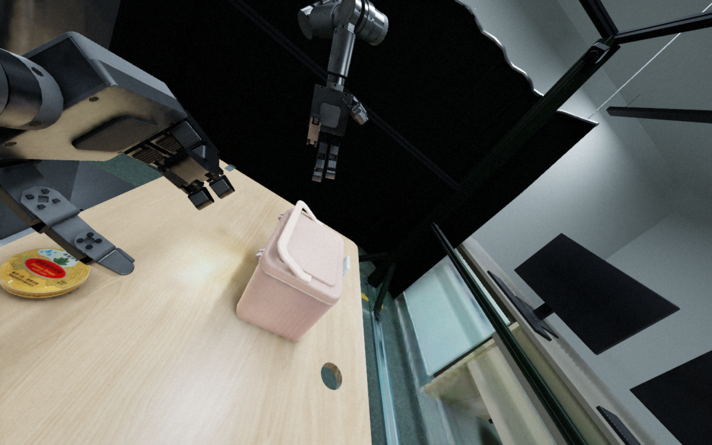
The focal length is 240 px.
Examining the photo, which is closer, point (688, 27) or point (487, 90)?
point (688, 27)

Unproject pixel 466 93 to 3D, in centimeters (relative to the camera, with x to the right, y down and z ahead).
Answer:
(67.9, -79.2, 148.5)

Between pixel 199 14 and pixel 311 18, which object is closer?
pixel 311 18

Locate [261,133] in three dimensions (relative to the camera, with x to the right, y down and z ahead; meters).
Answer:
(-0.653, -0.615, 1.663)

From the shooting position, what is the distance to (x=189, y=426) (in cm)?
29.3

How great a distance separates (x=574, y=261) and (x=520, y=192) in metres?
0.477

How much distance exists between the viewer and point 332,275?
1.464 feet

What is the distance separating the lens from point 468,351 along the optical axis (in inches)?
51.84

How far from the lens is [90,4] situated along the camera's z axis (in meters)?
0.342

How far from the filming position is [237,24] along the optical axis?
1366 mm

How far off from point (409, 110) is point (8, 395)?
1764mm

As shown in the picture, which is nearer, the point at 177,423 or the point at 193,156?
the point at 193,156

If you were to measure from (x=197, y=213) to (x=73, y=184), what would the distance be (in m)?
0.236

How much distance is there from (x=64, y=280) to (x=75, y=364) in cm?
10.7

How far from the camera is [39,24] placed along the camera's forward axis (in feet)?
0.998

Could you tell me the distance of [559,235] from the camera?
4.930ft

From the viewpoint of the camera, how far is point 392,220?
207.1cm
